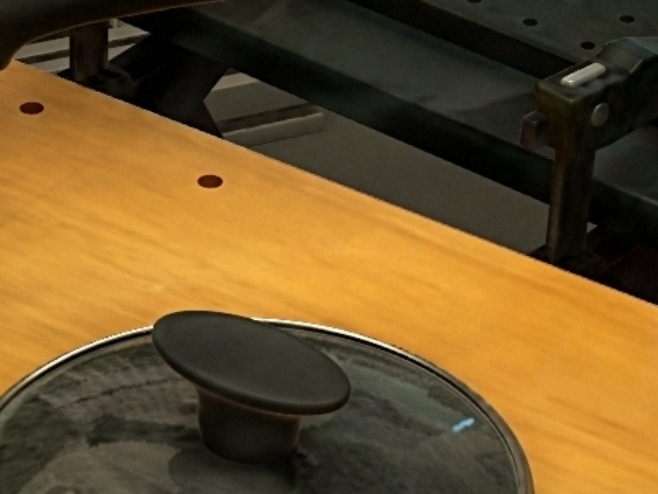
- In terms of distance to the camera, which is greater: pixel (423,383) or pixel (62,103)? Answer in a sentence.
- Between pixel (423,383) and pixel (62,103), the more distant from the lens is pixel (62,103).
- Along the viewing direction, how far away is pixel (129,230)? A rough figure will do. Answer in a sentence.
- Pixel (129,230) is at a depth of 111 cm.
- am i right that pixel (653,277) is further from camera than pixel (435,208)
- Nope.
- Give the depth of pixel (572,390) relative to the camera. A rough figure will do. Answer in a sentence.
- Pixel (572,390) sits 104 cm from the camera.
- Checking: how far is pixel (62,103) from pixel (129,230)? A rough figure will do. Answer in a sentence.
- The direct distance between pixel (62,103) and pixel (129,230) works out to 9 cm.
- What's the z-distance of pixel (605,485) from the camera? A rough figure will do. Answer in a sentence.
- The distance from the camera to pixel (605,485) comes out to 100 cm.
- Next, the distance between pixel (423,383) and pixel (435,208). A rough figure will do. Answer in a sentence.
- The distance from pixel (423,383) to pixel (435,208) is 149 cm.
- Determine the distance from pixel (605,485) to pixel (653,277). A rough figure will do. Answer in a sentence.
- distance from pixel (605,485) to pixel (653,277) is roughly 20 cm
